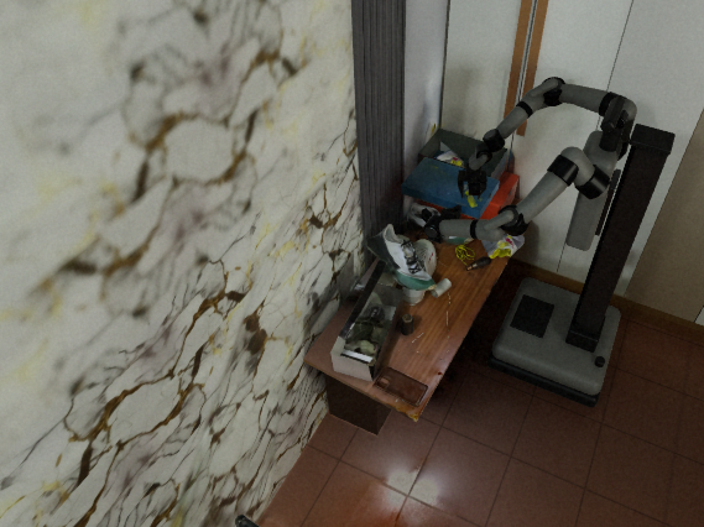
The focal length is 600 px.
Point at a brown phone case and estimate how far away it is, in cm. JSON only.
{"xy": [390, 382], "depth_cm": 197.8}
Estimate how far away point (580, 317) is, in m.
2.459
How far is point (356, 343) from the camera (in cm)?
199.7
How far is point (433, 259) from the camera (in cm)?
235.1
